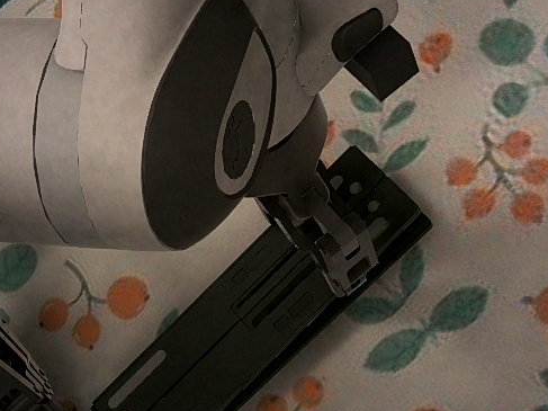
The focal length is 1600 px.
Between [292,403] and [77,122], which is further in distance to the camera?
[292,403]

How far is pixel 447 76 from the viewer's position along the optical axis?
97.5 centimetres

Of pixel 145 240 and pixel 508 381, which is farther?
pixel 508 381

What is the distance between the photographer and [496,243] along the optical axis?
0.916m

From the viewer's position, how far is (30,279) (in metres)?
1.025

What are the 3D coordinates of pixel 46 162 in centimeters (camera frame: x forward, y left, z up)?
(63.1, 8.9, 1.7)

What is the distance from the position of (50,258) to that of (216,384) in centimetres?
16.7

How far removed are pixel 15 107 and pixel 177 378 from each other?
13.17 inches

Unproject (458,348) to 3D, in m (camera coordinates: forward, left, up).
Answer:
(0.898, -0.103, -0.080)

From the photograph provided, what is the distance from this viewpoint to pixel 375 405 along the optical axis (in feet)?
2.958

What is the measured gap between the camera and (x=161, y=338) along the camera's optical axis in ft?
3.114

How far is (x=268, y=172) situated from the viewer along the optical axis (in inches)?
31.19

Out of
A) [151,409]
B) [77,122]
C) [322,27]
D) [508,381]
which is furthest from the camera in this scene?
[151,409]

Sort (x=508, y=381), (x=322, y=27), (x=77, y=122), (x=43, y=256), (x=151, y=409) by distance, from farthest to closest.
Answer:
(x=43, y=256) > (x=151, y=409) > (x=508, y=381) > (x=322, y=27) > (x=77, y=122)

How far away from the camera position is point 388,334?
917 mm

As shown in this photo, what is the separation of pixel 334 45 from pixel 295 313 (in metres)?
0.212

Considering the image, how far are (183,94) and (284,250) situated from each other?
12.70 inches

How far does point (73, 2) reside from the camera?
63.3cm

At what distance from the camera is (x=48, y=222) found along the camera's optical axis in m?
0.649

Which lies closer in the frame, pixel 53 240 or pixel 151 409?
pixel 53 240

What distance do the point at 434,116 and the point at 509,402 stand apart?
7.39 inches

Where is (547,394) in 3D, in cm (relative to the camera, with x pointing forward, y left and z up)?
(86.7, -14.8, -10.2)

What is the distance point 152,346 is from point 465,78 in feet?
0.811
